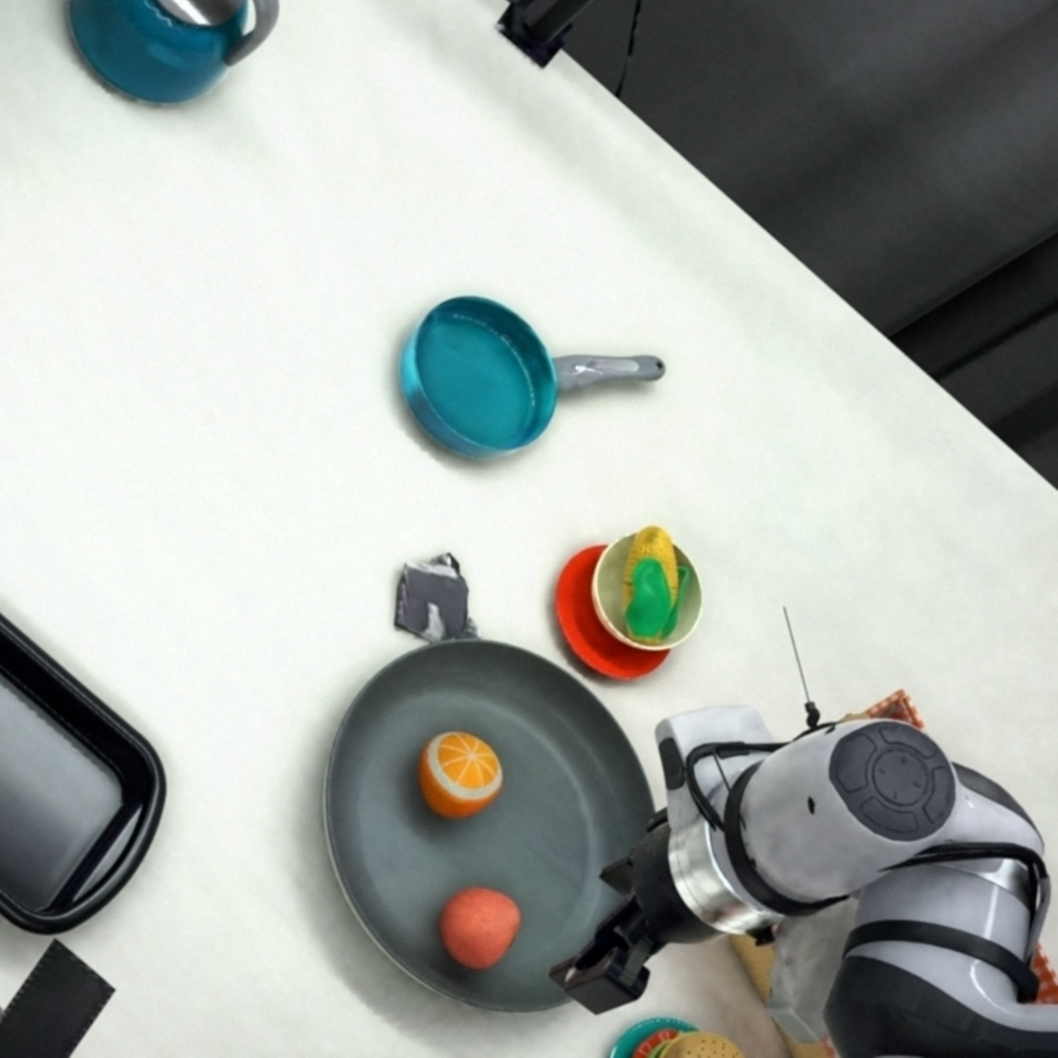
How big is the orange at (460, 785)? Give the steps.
Real span: about 5.6 cm
Edges: (460, 732), (460, 817)
Span in pixels = 817 - 732 = 85 px
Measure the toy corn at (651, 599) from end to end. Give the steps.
Real span: about 7.7 cm
Edges: (643, 641), (665, 530)
Span in pixels = sqrt((665 - 643)^2 + (641 - 530)^2) = 113 px
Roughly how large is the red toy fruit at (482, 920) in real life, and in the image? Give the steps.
Real span: about 5.1 cm
Edges: (450, 953), (506, 897)
Span in pixels = sqrt((506 - 450)^2 + (953 - 897)^2) = 79 px
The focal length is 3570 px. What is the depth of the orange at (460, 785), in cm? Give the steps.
Depth = focal length * real span / span in pixels = 3570 * 5.6 / 85 = 235.2 cm
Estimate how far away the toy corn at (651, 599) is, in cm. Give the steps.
Depth = focal length * real span / span in pixels = 3570 * 7.7 / 113 = 243.3 cm
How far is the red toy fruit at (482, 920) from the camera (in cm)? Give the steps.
Depth = focal length * real span / span in pixels = 3570 * 5.1 / 79 = 230.5 cm
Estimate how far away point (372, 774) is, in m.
2.324
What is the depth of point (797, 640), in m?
2.539
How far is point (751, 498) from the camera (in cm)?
256.2
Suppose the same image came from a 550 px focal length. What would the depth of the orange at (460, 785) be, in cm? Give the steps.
Depth = focal length * real span / span in pixels = 550 * 5.6 / 85 = 36.2 cm
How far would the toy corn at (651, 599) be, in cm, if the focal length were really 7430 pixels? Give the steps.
Depth = focal length * real span / span in pixels = 7430 * 7.7 / 113 = 506.3 cm
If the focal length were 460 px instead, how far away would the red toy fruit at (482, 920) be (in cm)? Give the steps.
Depth = focal length * real span / span in pixels = 460 * 5.1 / 79 = 29.7 cm
